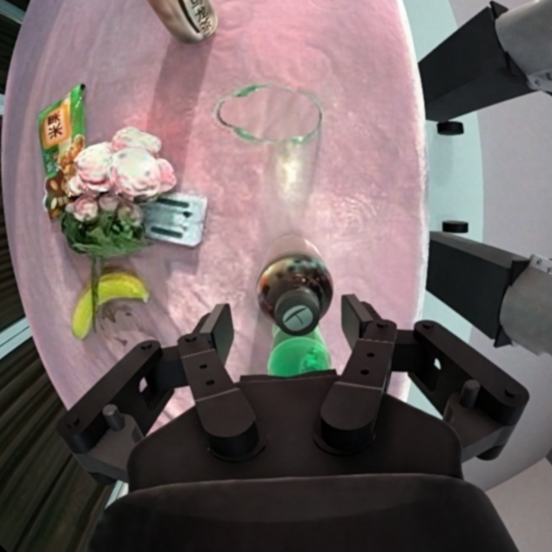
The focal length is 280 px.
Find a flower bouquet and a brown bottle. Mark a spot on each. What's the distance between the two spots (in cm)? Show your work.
Flower bouquet: pixel (93, 172), depth ≈ 23.5 cm
Brown bottle: pixel (295, 265), depth ≈ 20.0 cm
Difference in the image plane ≈ 23.6 cm
Depth difference = 23.5 − 20.0 = 3.5 cm
Straight-line distance = √(difference in the image plane² + depth difference²) = √(23.6² + 3.5²) = 23.9 cm
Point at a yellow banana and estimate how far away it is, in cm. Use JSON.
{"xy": [122, 286], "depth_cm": 32.9}
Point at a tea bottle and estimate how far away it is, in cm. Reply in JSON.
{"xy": [192, 23], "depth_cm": 22.8}
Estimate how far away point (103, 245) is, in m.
0.307
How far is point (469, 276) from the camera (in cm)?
48.9
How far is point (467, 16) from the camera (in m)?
0.796
